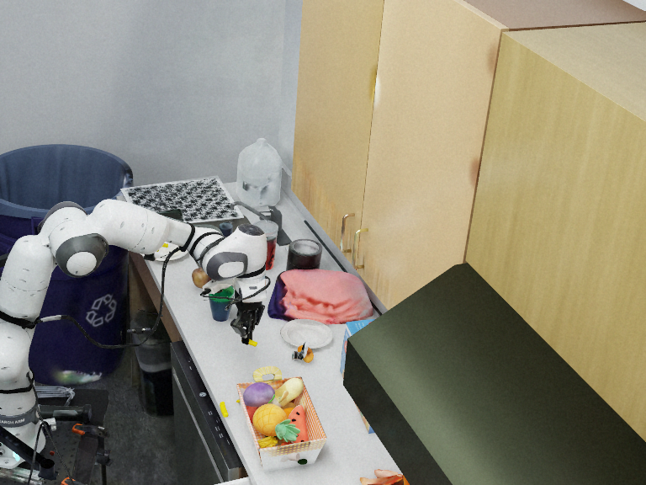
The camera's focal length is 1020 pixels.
**Question:** Tell me the distance between the camera and the white plate at [299, 333]. [cm] Format: JSON
**Answer:** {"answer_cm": 312}

**Question:** What's the camera's distance to the point at [343, 407], in cm? Format: JSON
**Answer:** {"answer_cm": 283}

**Question:** Check whether the distance from the camera to the plastic jug at [267, 173] is below 700cm. Format: JSON
**Answer:** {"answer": true}

**Question:** For my depth test, please say which of the pink cloth at [340, 295] and the cabinet door at [340, 33] is the farther object. Format: JSON
**Answer:** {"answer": "pink cloth"}

**Question:** what is distance of the point at [18, 327] to the camera
[cm] Format: JSON
**Answer:** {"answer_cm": 250}

